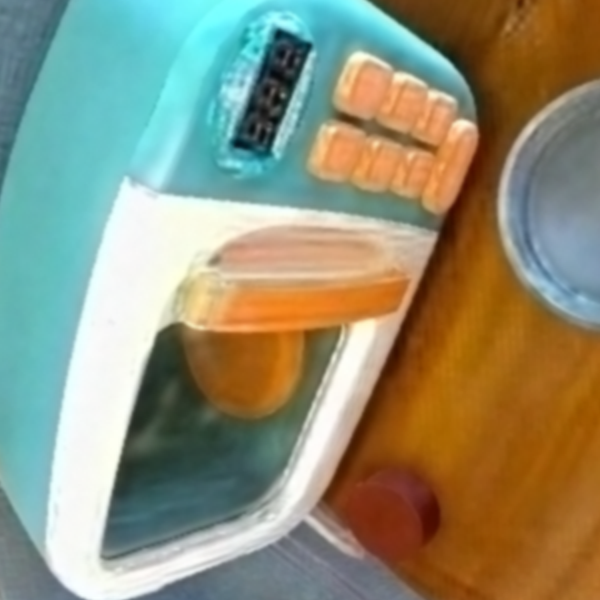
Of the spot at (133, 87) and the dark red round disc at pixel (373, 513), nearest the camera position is the spot at (133, 87).
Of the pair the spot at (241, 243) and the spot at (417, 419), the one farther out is the spot at (417, 419).
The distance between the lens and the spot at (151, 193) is 15.0 cm.
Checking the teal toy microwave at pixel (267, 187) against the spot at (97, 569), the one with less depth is the teal toy microwave at pixel (267, 187).
